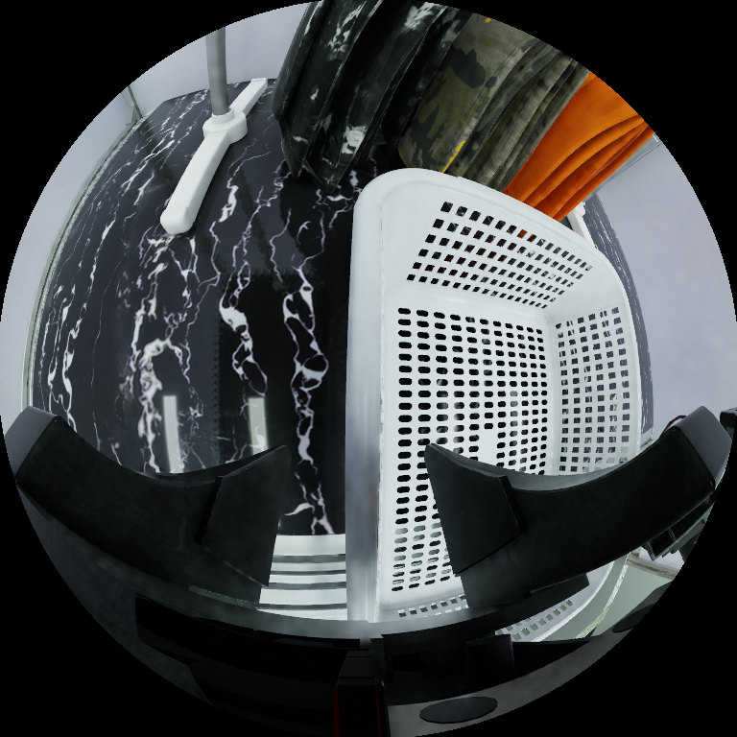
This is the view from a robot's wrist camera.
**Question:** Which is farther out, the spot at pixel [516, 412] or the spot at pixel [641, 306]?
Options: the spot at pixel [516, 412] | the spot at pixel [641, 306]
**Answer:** the spot at pixel [641, 306]

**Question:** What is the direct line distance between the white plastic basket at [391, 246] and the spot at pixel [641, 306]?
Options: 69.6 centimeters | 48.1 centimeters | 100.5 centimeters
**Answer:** 69.6 centimeters

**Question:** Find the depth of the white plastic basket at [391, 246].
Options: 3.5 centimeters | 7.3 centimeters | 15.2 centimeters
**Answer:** 15.2 centimeters

